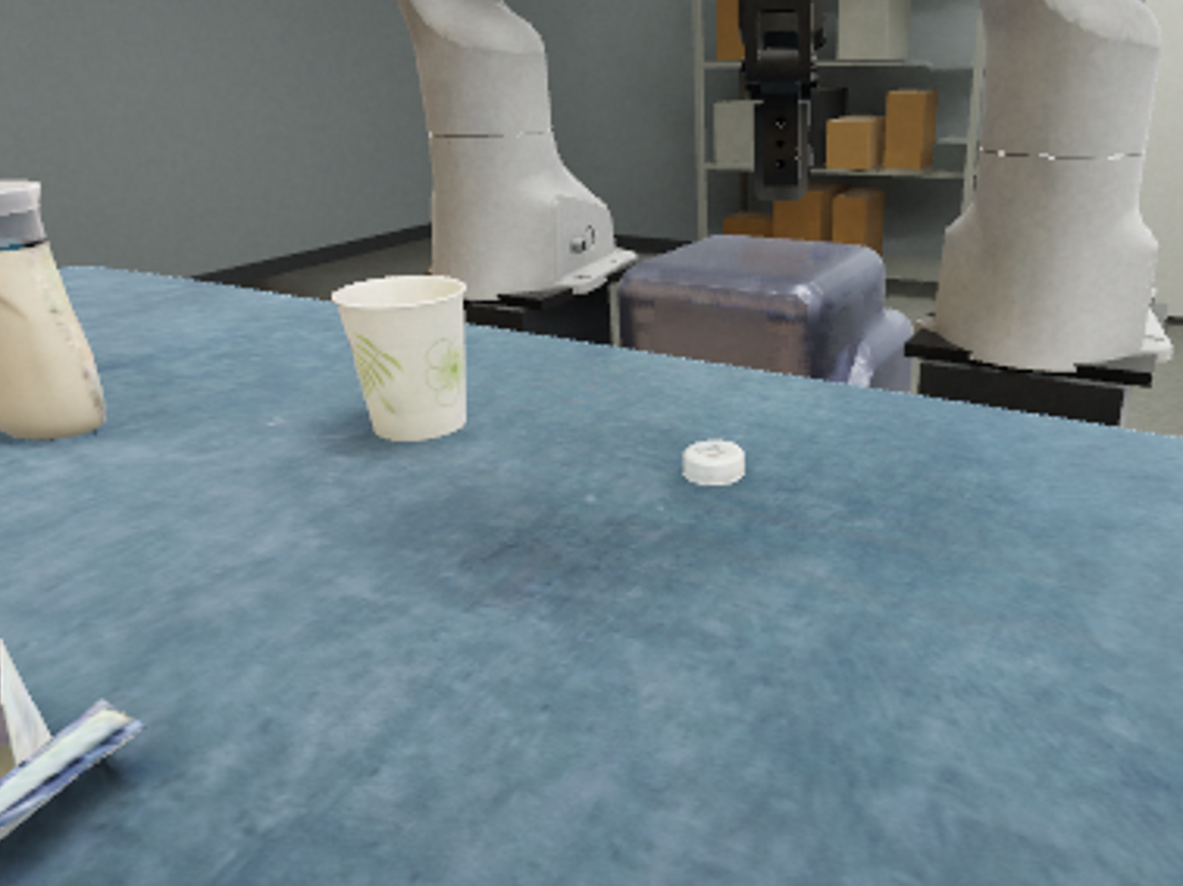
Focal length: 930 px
Measured across, the paper cup at (402, 377) comes to 5.9 centimeters.
Seen from the camera, the cream bottle at (57, 396) lies at a depth of 53.9 centimeters.
The distance of the paper cup at (402, 377) from the cream bottle at (57, 396) is about 20.5 centimeters.
